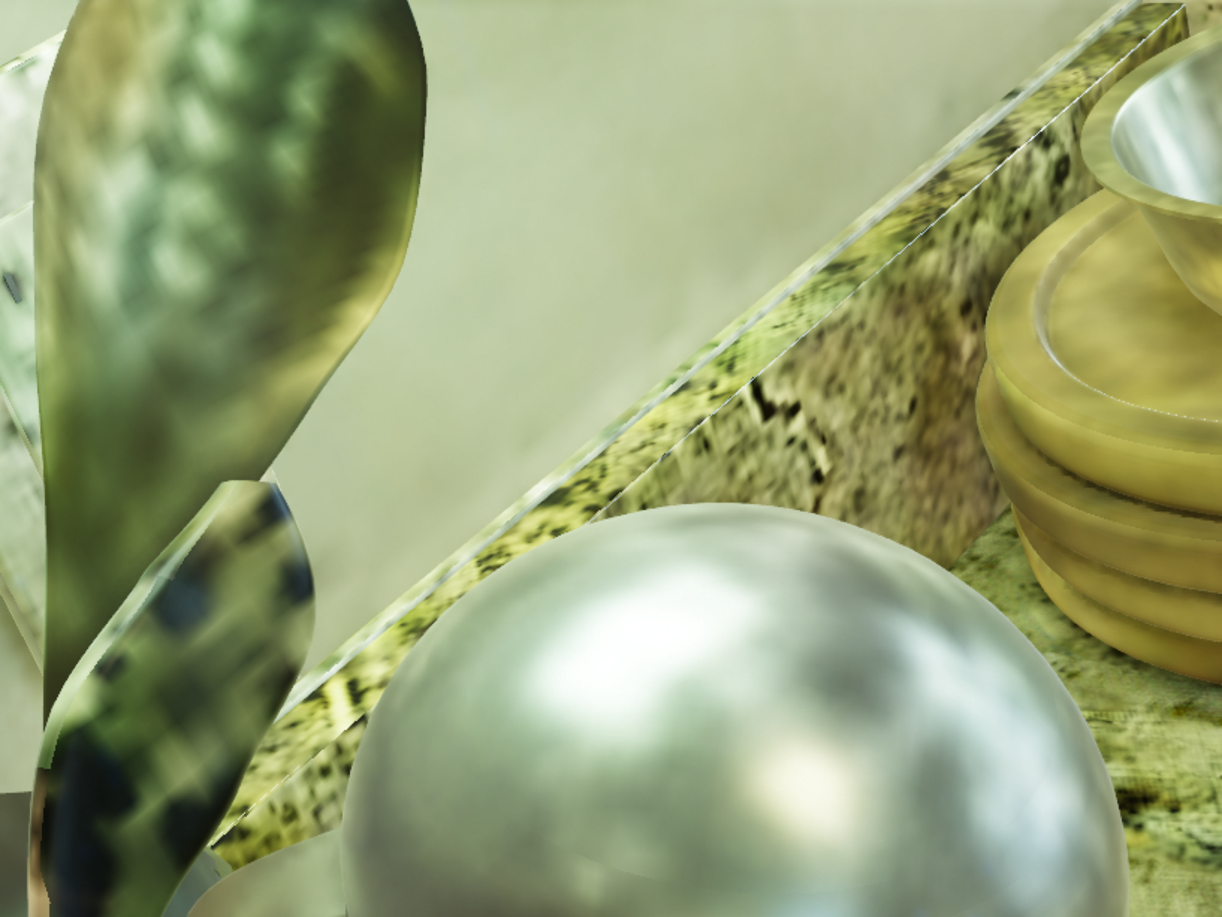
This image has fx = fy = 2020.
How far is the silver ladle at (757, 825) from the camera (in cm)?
21.0
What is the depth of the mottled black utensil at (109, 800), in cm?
24.7
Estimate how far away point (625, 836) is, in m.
0.19
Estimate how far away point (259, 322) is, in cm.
26.4
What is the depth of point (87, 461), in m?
0.25
